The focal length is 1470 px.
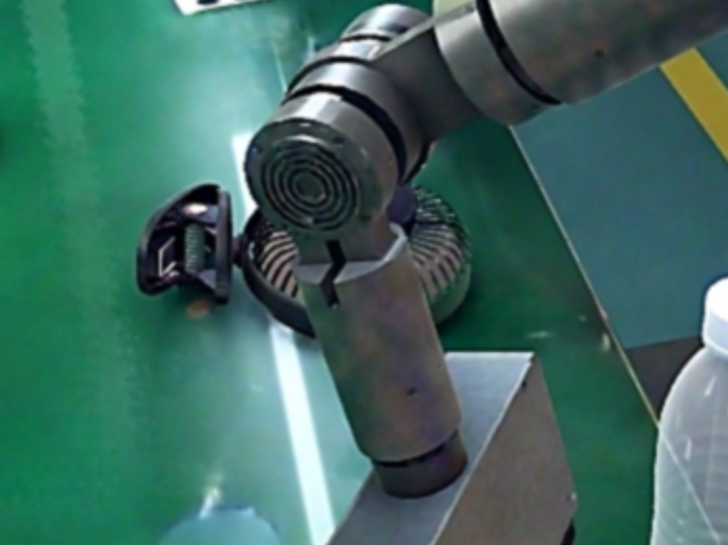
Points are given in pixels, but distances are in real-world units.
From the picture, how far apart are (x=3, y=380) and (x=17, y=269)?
121 mm

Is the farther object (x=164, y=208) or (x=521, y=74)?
(x=164, y=208)

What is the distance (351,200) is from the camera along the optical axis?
50.1 centimetres

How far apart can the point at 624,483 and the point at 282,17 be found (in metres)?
0.66

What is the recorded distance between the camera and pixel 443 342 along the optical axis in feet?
3.17

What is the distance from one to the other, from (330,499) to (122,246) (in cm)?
30.5

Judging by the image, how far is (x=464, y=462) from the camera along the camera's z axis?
56.6 centimetres

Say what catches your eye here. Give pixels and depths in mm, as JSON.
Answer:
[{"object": "clear water bottle", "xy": [710, 525], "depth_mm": 657}]

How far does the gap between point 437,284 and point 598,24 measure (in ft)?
1.69

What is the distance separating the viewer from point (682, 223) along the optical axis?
2.33m

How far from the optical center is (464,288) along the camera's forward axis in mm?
994

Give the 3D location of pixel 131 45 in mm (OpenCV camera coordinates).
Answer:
(-206, -203, 1328)

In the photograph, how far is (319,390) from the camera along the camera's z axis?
3.071 feet

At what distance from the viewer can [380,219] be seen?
518 millimetres

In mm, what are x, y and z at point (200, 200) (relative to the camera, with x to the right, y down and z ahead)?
(-114, -51, 1045)

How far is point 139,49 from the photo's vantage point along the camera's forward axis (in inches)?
52.00
